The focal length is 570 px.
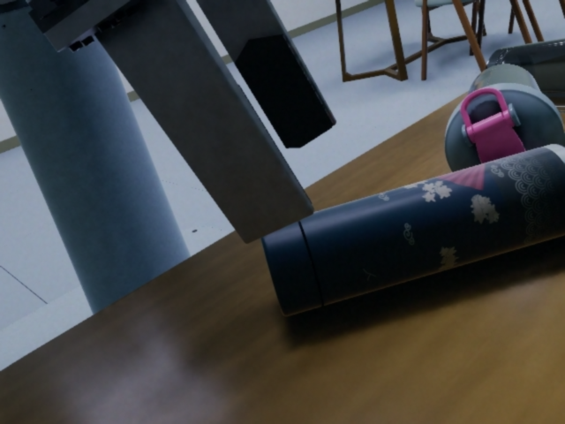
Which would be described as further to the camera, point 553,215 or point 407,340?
point 553,215

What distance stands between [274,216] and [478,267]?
249 millimetres

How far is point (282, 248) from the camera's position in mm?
379

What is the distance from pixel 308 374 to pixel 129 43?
9.31 inches

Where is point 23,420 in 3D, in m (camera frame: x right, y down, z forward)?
(-0.171, 0.137, 0.380)

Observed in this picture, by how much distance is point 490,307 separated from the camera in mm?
366

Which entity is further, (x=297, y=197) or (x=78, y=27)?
(x=297, y=197)

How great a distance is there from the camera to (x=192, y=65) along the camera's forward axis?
0.18m

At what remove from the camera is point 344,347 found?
1.201 feet

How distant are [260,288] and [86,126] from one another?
43.2 cm

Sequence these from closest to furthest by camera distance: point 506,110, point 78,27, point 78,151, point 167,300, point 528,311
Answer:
point 78,27 < point 528,311 < point 506,110 < point 167,300 < point 78,151

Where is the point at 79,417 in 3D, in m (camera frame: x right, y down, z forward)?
(-0.130, 0.131, 0.368)

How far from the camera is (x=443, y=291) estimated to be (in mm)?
394

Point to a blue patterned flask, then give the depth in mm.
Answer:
(463, 224), 379 mm

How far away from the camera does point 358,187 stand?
1.922 ft

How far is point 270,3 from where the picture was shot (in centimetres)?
27.3

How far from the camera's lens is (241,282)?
47.2cm

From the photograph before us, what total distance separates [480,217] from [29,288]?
193.6 cm
